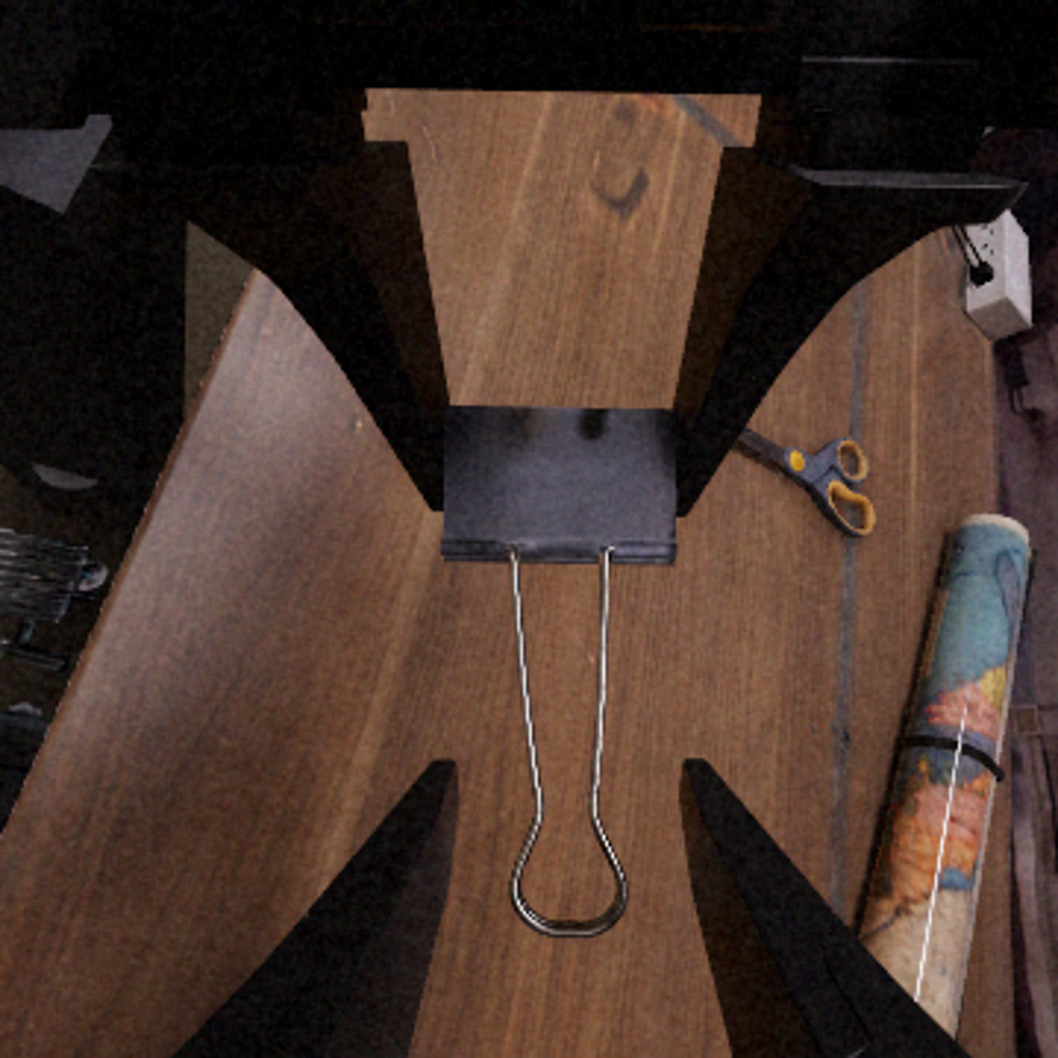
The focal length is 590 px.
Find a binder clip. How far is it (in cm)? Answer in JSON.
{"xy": [568, 465], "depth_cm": 12.7}
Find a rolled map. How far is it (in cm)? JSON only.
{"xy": [950, 724], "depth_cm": 45.9}
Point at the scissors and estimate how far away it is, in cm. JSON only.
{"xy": [800, 468], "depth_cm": 45.7}
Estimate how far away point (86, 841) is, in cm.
21.2
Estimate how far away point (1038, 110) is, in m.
0.111
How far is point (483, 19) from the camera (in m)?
0.074
